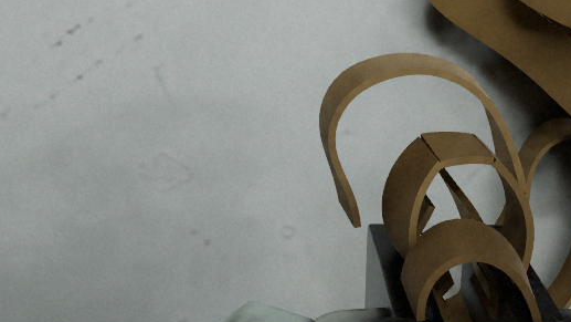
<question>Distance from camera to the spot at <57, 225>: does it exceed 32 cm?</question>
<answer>No</answer>
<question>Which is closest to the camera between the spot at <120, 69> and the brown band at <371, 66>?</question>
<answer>brown band at <371, 66></answer>
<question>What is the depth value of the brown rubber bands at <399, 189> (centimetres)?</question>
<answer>14.8</answer>
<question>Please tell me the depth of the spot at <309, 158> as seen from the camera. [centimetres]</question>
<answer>24.1</answer>
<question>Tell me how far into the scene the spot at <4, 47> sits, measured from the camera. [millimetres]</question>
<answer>230</answer>
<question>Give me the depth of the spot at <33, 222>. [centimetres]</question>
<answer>24.5</answer>
